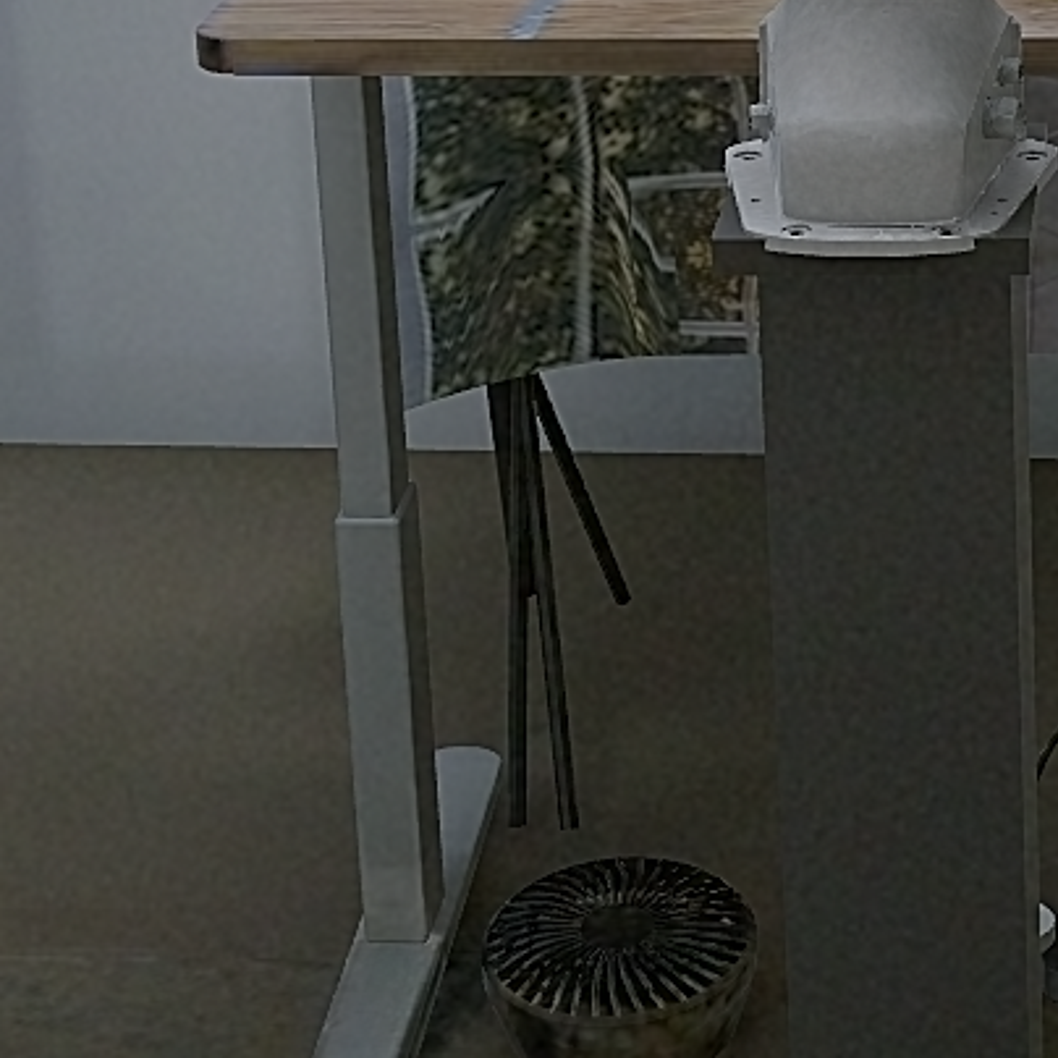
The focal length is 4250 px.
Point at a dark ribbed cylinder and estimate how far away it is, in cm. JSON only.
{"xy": [608, 1006], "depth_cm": 315.1}
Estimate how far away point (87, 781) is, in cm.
365.1
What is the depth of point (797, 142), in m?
2.273
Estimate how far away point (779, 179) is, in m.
2.309
